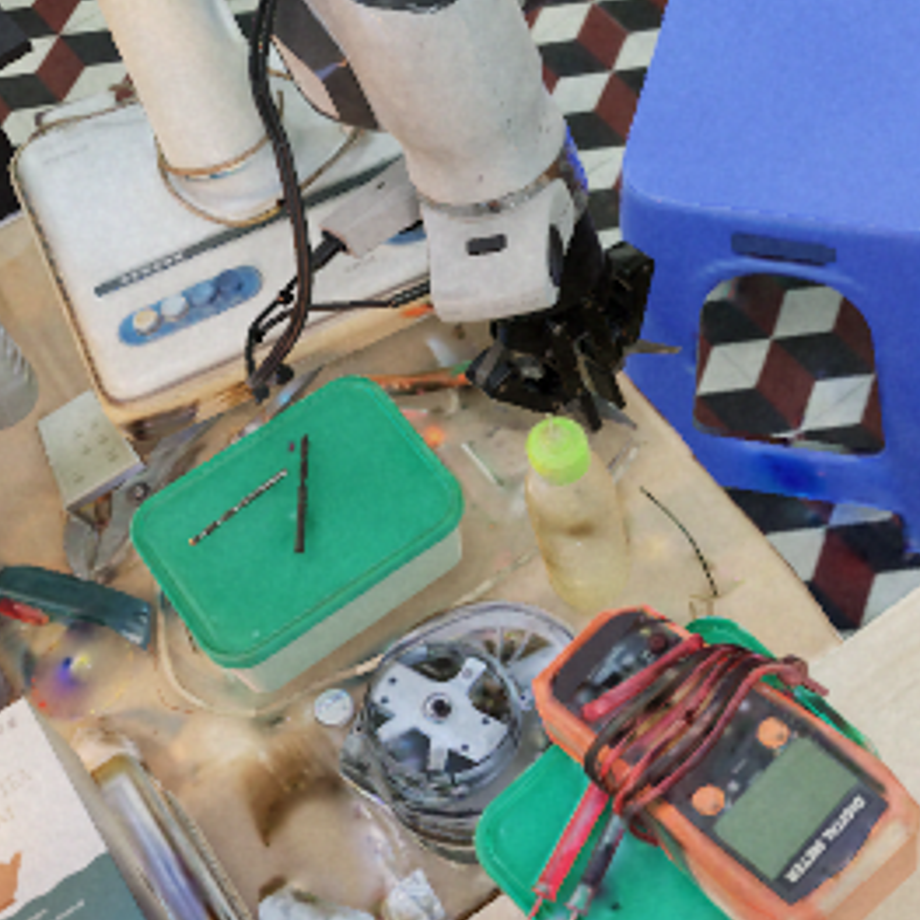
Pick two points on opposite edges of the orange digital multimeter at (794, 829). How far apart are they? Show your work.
Physical size ≈ 10.0 cm
Edge pixels: (709, 752), (879, 905)
Apparent size = √((879 − 709)² + (905 − 752)²) = 229 px
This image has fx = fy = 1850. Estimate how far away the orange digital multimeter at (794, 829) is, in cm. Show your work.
Distance from the camera = focal length × physical size / apparent size = 1850 × 10.0 / 229 = 80.8 cm
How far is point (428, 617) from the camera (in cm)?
106.0
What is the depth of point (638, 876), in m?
0.859
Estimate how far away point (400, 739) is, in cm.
101.7
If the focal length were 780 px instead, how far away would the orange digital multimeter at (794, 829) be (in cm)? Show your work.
Distance from the camera = focal length × physical size / apparent size = 780 × 10.0 / 229 = 34.1 cm
